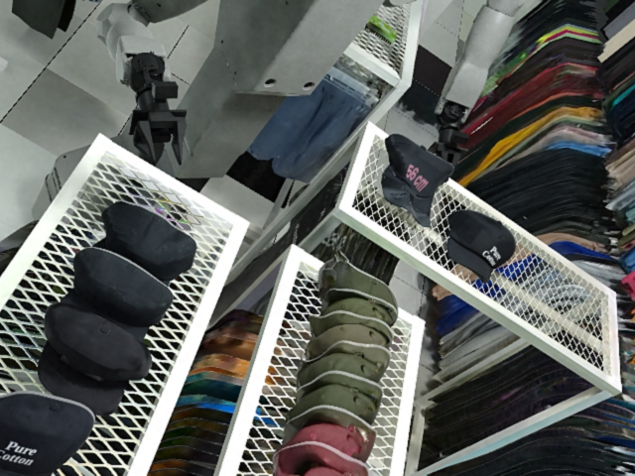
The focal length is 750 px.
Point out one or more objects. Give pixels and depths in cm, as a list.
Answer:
- black cap (57, 428): 116.2 cm
- olive cap (332, 387): 149.8 cm
- white rack (362, 139): 214.8 cm

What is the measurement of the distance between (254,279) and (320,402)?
111.3cm

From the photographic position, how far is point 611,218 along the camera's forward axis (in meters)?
2.964

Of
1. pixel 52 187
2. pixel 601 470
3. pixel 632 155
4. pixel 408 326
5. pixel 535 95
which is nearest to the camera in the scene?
pixel 408 326

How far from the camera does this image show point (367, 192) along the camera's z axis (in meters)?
2.129

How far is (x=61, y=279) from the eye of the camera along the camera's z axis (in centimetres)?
162.6

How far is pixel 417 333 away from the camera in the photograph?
184.2cm

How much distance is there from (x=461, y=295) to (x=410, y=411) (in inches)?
18.22

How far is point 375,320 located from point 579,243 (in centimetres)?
148.1

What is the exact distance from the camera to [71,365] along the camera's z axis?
4.279ft

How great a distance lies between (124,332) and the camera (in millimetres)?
1321

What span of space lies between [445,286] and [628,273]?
80.7 cm

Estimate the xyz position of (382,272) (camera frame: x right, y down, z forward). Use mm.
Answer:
(189, 99, 2175)

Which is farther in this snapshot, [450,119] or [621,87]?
[621,87]

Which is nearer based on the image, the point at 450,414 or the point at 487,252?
the point at 487,252

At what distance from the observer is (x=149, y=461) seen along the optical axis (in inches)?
51.53

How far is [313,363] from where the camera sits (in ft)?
5.135

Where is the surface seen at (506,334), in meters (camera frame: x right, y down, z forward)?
(0.704, 0.361, 2.806)
